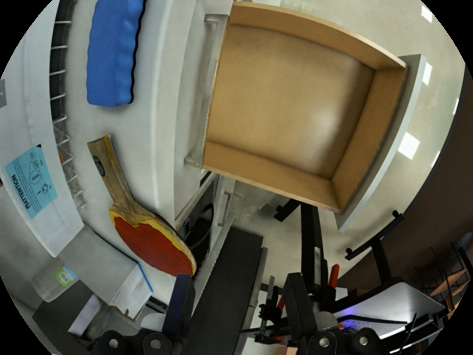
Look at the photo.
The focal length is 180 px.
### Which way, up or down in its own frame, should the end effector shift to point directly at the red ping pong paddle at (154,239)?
It's down.

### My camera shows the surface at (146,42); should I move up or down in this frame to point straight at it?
Direction: up.

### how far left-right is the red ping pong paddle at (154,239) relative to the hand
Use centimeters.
Should be 10.7 centimeters left.

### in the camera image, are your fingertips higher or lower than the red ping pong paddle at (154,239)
The fingertips are lower in the camera image.

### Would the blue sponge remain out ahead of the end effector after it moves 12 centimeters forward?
No

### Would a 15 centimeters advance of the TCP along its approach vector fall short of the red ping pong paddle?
No

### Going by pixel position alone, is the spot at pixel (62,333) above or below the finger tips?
In the camera image, the spot at pixel (62,333) is below the finger tips.

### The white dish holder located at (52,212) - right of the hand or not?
No

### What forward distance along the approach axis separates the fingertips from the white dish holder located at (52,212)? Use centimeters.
About 7.1 centimeters.

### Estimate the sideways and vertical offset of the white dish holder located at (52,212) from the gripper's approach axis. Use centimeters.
Shift 29.3 centimeters left and 2.3 centimeters down.

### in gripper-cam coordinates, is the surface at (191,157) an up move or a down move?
Go up.

